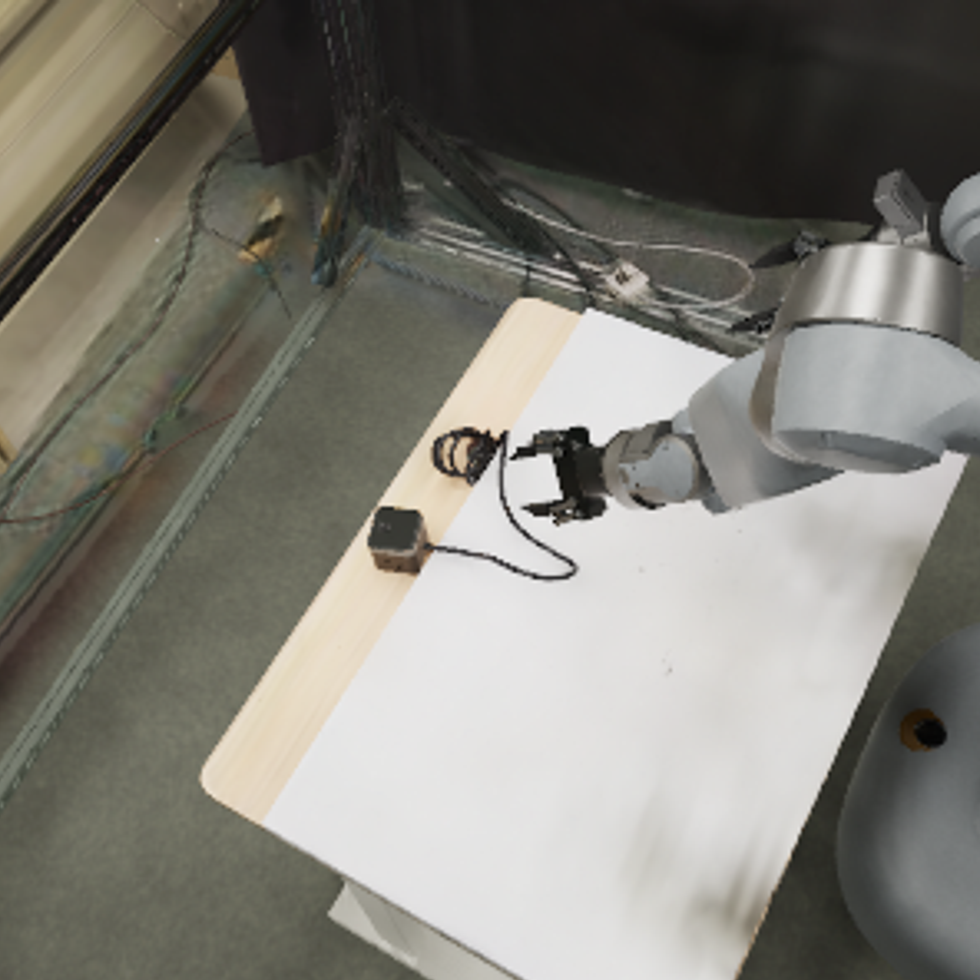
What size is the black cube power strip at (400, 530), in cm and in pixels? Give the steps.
Actual span ≈ 7.8 cm
Opposite edges: (400, 507), (400, 572)
Apparent span = 572 - 507 = 65 px
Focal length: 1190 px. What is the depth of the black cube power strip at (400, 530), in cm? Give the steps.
Distance from the camera = focal length × actual span / apparent span = 1190 × 7.8 / 65 = 142.8 cm
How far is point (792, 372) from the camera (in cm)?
63.3
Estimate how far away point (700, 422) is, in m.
0.881
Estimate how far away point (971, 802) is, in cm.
158.0
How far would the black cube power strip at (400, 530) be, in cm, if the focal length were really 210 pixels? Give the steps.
Distance from the camera = focal length × actual span / apparent span = 210 × 7.8 / 65 = 25.2 cm
